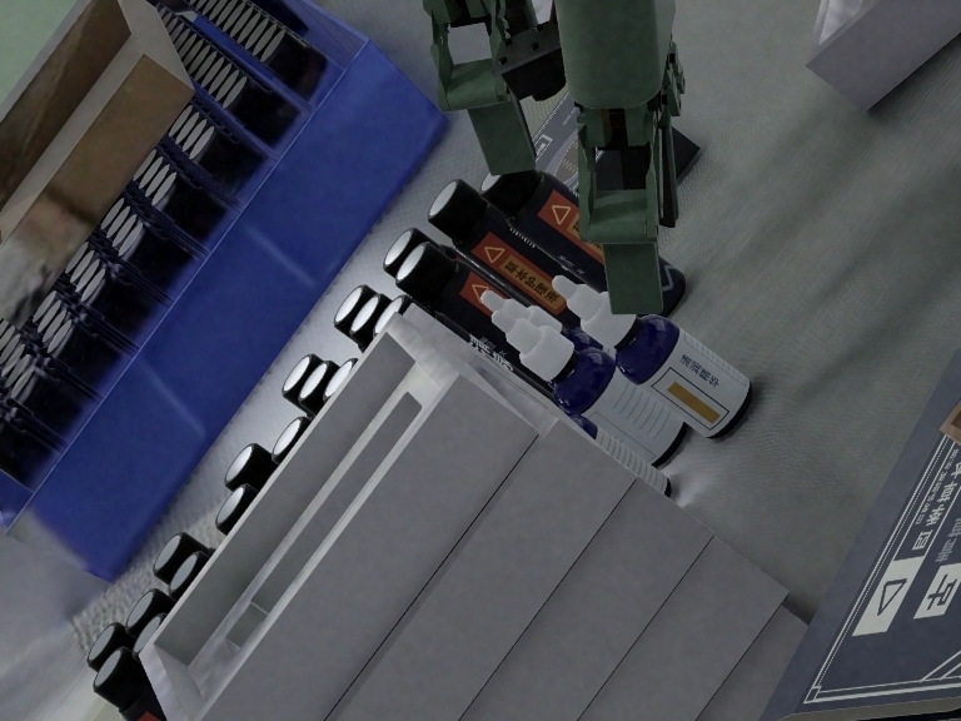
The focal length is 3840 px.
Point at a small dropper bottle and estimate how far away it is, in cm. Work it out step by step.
Position in the image: (668, 371)
Edges: (627, 333), (741, 419)
Size in pixels = sqrt((741 - 627)^2 + (419 - 333)^2) = 143 px
Real size: about 6.6 cm
Depth = focal length * real size / size in pixels = 3840 * 6.6 / 143 = 177.2 cm
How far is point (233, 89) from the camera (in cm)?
253.1
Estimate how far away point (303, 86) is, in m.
2.508
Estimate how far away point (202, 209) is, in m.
2.514
